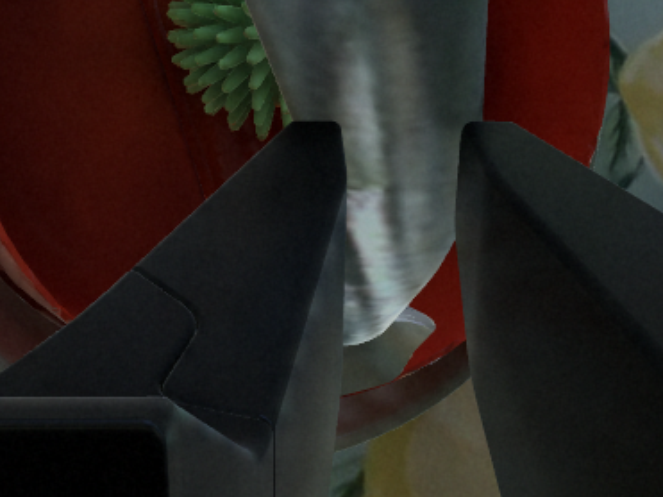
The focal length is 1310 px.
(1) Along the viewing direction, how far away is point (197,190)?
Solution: Its depth is about 271 millimeters.
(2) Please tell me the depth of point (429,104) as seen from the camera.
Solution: 103 millimeters from the camera.
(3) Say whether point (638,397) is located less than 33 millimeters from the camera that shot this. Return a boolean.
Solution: false
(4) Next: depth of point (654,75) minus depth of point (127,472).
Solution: 312 millimeters, approximately.
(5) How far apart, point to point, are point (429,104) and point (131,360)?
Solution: It's about 46 millimeters.
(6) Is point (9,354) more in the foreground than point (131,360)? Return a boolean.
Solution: false
